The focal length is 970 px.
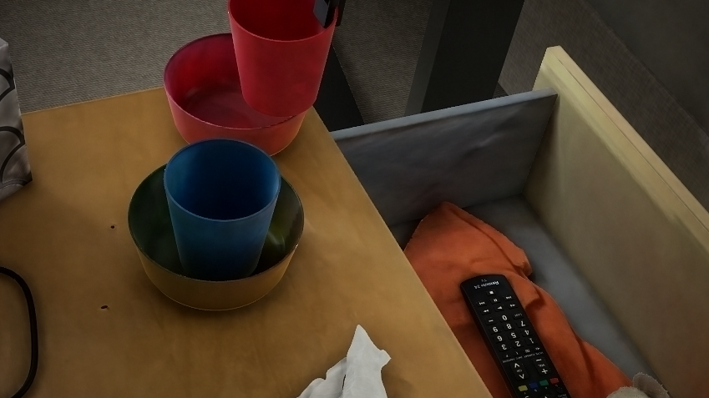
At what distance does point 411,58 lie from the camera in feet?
6.804

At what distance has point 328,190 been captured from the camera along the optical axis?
766 millimetres

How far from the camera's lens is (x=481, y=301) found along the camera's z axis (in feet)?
3.138

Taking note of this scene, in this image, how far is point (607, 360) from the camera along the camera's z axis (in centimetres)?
95.0

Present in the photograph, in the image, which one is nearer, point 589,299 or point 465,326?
point 465,326

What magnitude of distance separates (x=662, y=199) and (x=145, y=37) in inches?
53.13

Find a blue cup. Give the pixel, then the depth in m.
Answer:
(207, 214), 0.710 m

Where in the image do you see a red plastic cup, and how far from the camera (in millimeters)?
(281, 62), 672 millimeters

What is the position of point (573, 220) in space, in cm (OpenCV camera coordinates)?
(23.4, 2.3, 104.0)

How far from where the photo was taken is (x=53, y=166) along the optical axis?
0.746 meters

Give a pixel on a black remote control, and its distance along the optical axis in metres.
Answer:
(515, 346), 0.922 metres

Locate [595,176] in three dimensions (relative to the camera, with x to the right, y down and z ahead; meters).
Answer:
(0.244, -0.023, 0.989)

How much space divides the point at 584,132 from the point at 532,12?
31.63 inches

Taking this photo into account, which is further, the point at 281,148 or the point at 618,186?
the point at 618,186

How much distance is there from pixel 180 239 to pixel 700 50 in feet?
3.276

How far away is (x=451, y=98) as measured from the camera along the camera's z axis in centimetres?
125.6

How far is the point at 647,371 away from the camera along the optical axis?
96.8cm

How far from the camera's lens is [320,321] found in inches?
26.71

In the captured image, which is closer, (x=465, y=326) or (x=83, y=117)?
(x=83, y=117)

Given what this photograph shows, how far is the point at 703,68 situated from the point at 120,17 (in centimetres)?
118.6
